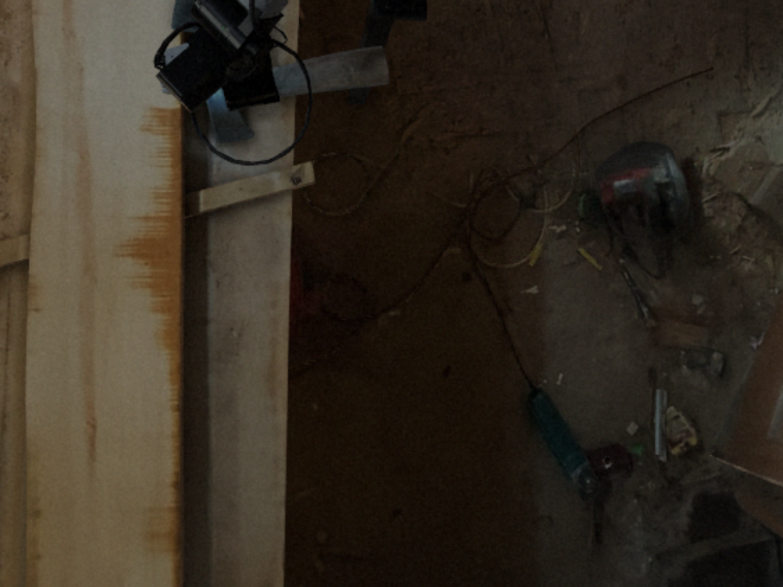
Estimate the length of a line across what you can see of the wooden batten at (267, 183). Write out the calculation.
Actual size ≈ 18.7 cm
Opposite edges: (185, 206), (314, 171)
Apparent size = √((314 - 185)² + (206 - 171)²) = 134 px
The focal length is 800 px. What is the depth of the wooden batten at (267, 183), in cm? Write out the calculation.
Depth = focal length × actual size / apparent size = 800 × 18.7 / 134 = 111.6 cm
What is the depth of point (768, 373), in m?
2.039
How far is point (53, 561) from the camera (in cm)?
103.8
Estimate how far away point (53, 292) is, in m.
1.063
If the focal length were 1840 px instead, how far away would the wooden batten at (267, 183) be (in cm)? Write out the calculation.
Depth = focal length × actual size / apparent size = 1840 × 18.7 / 134 = 256.8 cm
